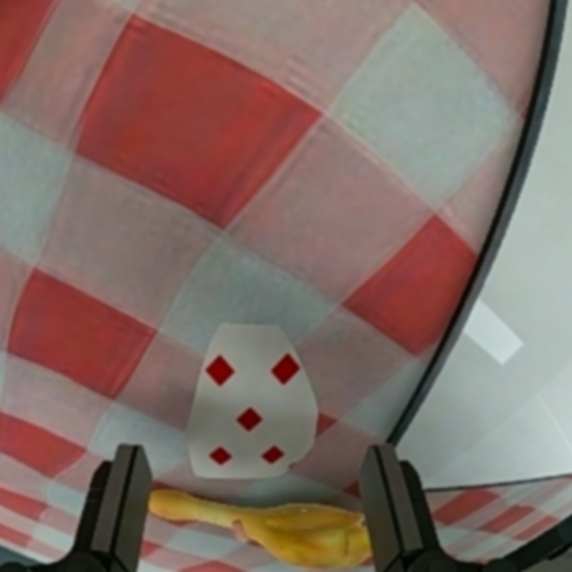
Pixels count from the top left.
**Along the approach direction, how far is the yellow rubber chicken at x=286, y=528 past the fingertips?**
0.9 cm.

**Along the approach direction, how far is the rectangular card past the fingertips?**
3.0 cm.

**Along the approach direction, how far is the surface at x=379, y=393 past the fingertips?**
3.1 cm.

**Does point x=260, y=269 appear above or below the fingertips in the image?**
Above.

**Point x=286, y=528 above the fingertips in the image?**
No.

